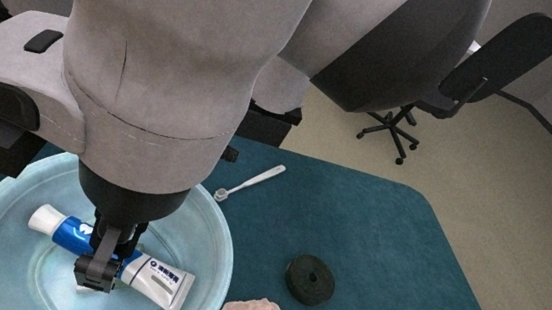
Operator: the depth at the toothpaste tube near (161, 289)? Use meters. A rough figure will do. Number only.
Robot: 0.34
Operator: Can you estimate how wide the black round disc near (309, 292) actually is? Use meters. A rough figure will do. Number only.
Robot: 0.08
Operator: Depth to the toothbrush near (221, 194), please. Use meters. A rough figure will do. Number only.
Robot: 0.50
Operator: What's the straight distance from the black round disc near (309, 292) over to the toothpaste tube near (161, 289)? Use meters. A rough figure will do. Number only.
Robot: 0.22
Operator: How far away from the viewer does the black round disc near (309, 292) sit? Use meters. A rough figure will do. Number only.
Robot: 0.44
